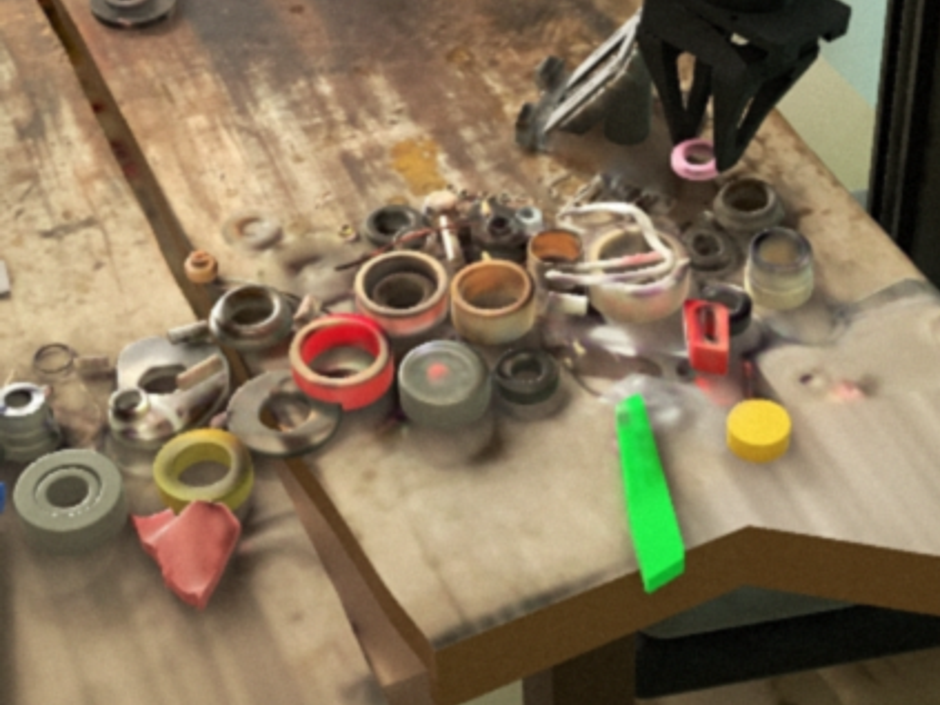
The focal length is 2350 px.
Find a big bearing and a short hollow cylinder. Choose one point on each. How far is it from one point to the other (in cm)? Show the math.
Big bearing: at (76, 477), depth ≈ 114.6 cm
Short hollow cylinder: at (492, 321), depth ≈ 121.7 cm
Offset across the image ≈ 21.4 cm
Depth offset = 121.7 - 114.6 = 7.1 cm
Distance = √(offset across the image² + depth offset²) = √(21.4² + 7.1²) = 22.5 cm
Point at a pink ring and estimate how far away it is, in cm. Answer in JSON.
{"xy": [678, 152], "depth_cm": 123.4}
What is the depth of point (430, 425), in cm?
118.4
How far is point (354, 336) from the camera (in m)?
1.223
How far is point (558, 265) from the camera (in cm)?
124.4
